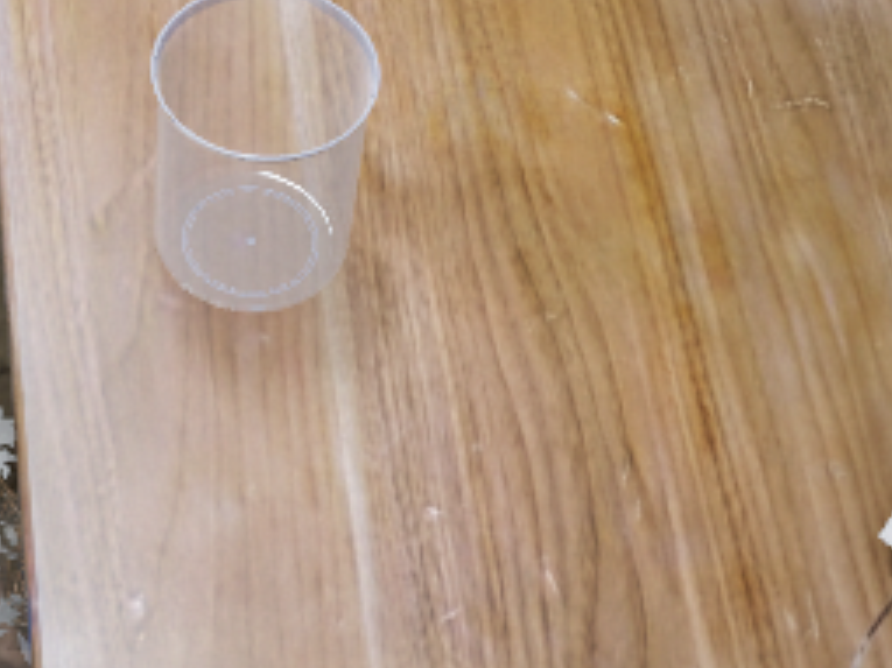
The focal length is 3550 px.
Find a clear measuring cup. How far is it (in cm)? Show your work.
Pixel: (267, 64)
Opposite edges: (157, 144), (363, 139)
Span in pixels = sqrt((363 - 157)^2 + (144 - 139)^2) = 206 px
Actual span: about 6.9 cm
Distance from the camera = focal length * actual span / span in pixels = 3550 * 6.9 / 206 = 118.9 cm
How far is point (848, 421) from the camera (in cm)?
121.5
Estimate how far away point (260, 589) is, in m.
1.170
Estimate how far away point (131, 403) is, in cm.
121.4
